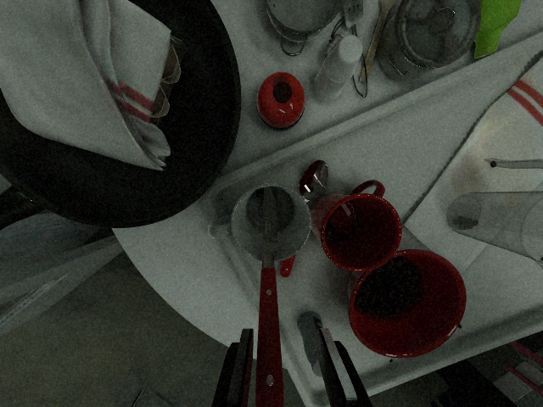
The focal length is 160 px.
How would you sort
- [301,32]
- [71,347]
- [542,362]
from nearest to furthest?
[301,32], [542,362], [71,347]

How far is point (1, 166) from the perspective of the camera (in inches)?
7.21

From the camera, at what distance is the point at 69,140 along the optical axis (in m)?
0.20

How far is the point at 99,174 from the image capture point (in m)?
0.24

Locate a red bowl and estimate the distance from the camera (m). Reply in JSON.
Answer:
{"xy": [394, 339], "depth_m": 0.244}

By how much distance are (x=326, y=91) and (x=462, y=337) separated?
0.49m

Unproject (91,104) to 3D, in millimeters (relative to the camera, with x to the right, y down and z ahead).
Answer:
(-189, -103, 165)

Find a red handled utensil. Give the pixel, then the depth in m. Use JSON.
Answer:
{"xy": [269, 391], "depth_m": 0.095}

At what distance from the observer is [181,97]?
226 mm

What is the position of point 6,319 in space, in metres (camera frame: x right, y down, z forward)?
(-1.125, 0.491, 0.667)

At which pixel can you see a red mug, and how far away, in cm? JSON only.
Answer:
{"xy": [366, 220], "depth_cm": 23.1}

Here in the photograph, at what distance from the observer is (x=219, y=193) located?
241mm

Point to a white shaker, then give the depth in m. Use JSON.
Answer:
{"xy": [338, 72], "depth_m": 0.180}

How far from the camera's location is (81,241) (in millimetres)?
925

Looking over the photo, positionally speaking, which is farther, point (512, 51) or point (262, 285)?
point (512, 51)

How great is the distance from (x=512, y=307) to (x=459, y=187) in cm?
25.7

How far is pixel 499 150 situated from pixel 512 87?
0.09 m

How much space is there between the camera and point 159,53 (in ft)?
0.49

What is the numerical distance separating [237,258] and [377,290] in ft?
0.78

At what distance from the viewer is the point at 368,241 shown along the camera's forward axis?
215 mm

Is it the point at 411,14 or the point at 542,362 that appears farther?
the point at 542,362
